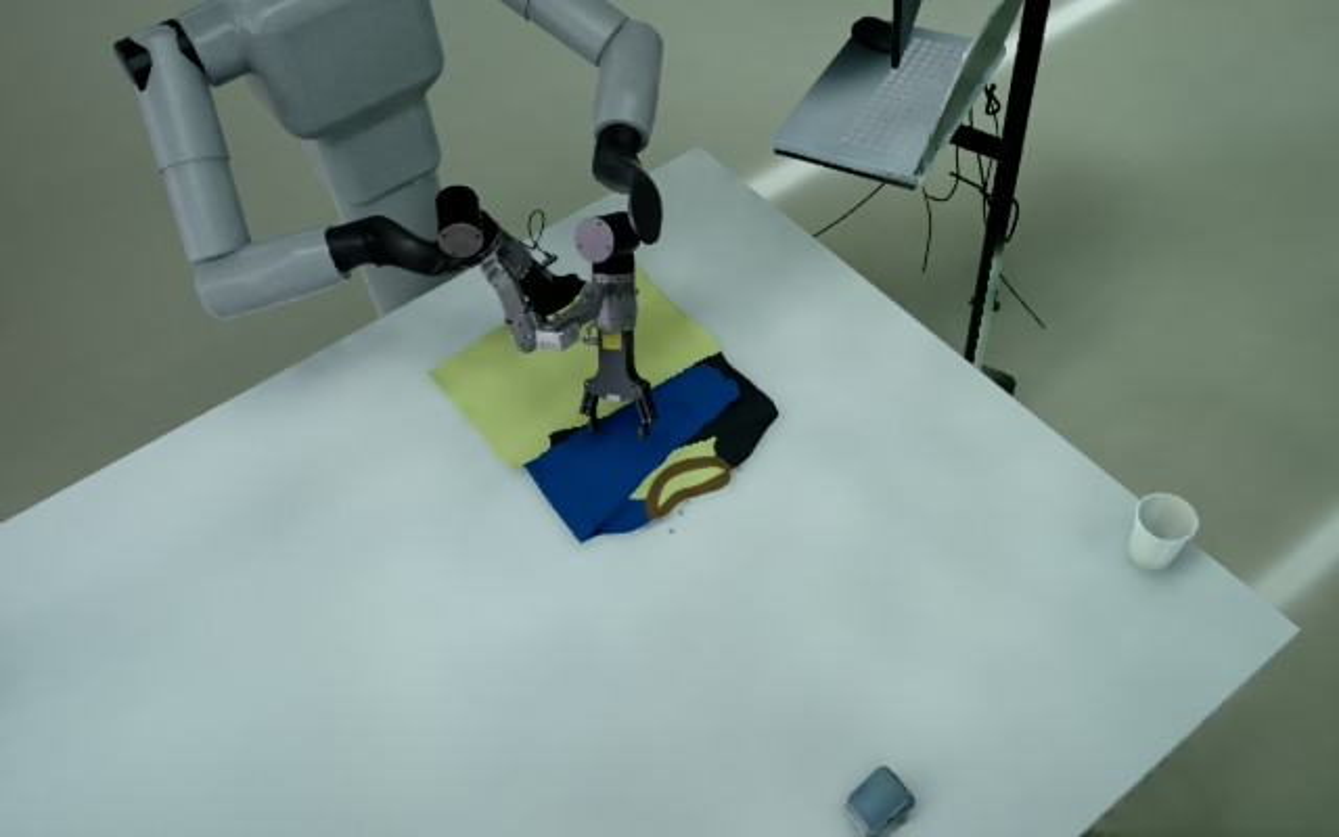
How far should the jaws open to grab the small grey blue clip located at (875, 800)?
0.2 feet
How far should the jaws open to grab the white cup located at (1162, 545)?
0.3 feet
Between the small grey blue clip located at (875, 800) and the laptop located at (888, 141), which is further from where the shot was taken?
the laptop
Looking at this photo, what's the depth of the white cup located at (1162, 545)?
4.6 feet
